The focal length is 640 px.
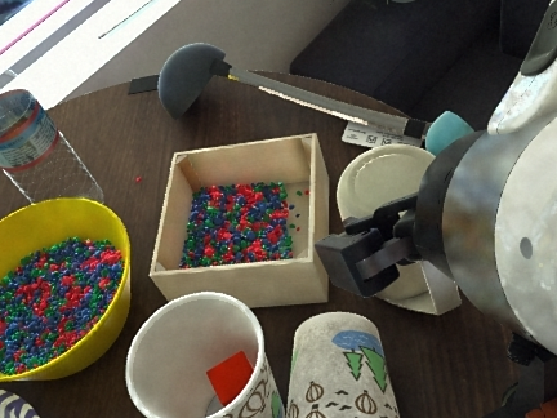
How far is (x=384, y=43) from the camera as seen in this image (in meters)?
1.411

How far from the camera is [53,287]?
57.2 cm

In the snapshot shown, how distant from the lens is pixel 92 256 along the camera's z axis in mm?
578

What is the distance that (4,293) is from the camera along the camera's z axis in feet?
1.893

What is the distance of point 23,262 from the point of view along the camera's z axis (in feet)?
1.926

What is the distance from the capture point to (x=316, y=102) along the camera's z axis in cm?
62.3

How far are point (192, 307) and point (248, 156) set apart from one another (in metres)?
0.194

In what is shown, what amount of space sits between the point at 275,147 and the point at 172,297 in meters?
0.157

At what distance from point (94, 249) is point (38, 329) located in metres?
0.084

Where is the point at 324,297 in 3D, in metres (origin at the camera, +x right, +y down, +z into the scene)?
(0.036, 0.071, 0.511)

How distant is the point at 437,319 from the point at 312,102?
0.812 ft

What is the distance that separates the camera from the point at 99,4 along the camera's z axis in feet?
4.139

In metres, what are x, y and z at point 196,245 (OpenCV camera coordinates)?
(-0.073, 0.033, 0.567)

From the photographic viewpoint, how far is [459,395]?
447 millimetres

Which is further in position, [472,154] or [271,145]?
[271,145]

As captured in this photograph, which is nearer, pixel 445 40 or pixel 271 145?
pixel 271 145

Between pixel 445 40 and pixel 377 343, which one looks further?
pixel 445 40
